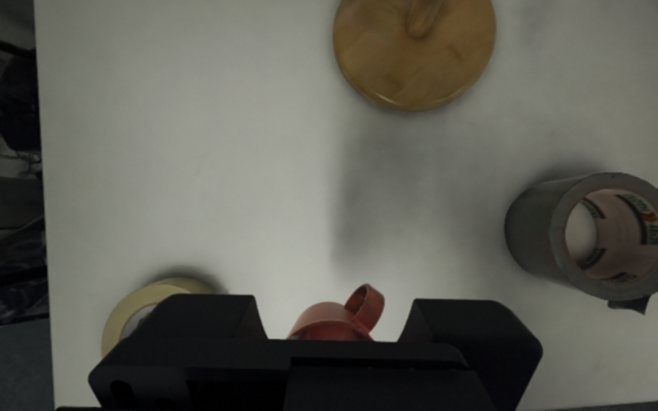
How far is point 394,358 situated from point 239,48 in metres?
0.312

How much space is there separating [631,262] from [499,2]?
0.278 metres

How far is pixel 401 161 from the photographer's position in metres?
0.243

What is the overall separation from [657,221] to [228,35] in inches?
16.84

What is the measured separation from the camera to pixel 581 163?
237 millimetres

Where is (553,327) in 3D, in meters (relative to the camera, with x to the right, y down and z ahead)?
(0.222, 0.120, 0.231)

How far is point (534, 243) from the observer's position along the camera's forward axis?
0.660ft

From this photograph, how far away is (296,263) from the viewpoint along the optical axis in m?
0.242

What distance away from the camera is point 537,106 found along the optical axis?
241 mm

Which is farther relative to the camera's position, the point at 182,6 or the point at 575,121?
the point at 182,6

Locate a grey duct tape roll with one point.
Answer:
(635,209)

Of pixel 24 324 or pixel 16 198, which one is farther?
pixel 24 324

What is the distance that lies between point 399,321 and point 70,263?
35.3 centimetres

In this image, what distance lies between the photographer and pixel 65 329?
248mm

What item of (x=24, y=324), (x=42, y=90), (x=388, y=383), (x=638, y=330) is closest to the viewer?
(x=388, y=383)

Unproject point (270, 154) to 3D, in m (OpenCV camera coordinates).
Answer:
(-0.062, -0.054, 0.248)

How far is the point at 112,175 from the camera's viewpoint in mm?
254

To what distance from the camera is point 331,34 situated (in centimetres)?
25.2
